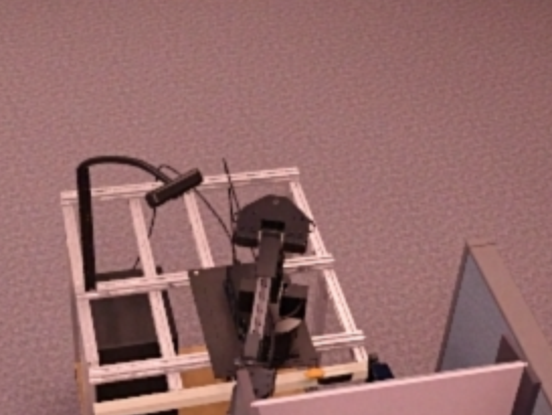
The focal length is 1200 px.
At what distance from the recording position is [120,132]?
3299 mm

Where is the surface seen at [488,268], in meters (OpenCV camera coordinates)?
(0.322, 0.092, 1.810)

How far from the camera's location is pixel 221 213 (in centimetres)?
306.0

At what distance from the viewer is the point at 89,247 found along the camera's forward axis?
199.9 centimetres

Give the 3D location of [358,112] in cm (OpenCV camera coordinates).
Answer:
(23.8, -27.3, 343.3)

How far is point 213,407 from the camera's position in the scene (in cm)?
245.5

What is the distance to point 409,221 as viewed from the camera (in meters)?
3.075

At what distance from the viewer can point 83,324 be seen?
2.021m

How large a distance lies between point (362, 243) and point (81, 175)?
122.9 centimetres

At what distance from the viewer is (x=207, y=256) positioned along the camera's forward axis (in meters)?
2.176

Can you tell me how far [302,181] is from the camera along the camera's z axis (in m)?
3.179

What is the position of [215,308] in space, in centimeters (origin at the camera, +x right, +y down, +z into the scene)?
(-10.3, 17.2, 203.1)

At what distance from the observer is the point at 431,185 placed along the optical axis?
3.195 metres
